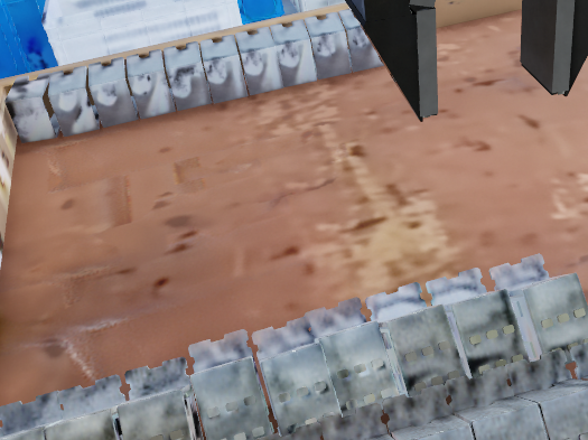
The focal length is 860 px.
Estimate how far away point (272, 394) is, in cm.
30.1
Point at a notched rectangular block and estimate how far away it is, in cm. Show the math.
Location: (148, 80)
Edge pixels: (142, 58), (158, 115)
Apparent span = sqrt((158 - 142)^2 + (115 - 58)^2) = 59 px
Physical span: about 3.7 cm
Distance = focal length * physical span / apparent span = 860 * 3.7 / 59 = 53.9 cm
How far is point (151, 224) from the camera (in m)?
0.454
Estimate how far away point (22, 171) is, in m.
0.512
